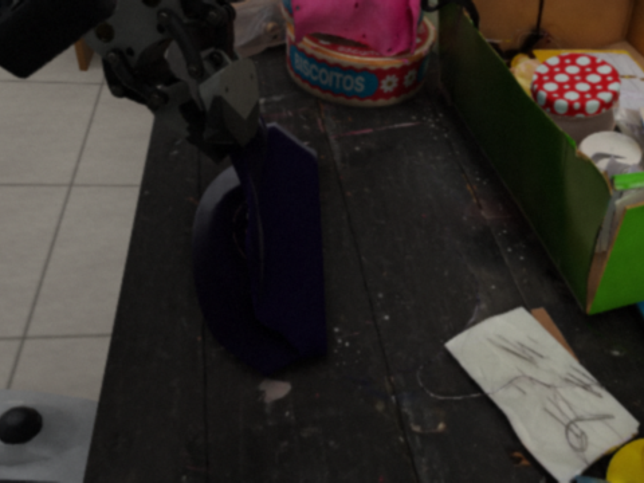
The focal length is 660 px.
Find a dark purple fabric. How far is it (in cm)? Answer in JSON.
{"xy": [236, 278], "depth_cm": 42.1}
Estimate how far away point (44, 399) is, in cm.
80.2
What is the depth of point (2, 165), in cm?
157.9
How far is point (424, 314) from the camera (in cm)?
43.0
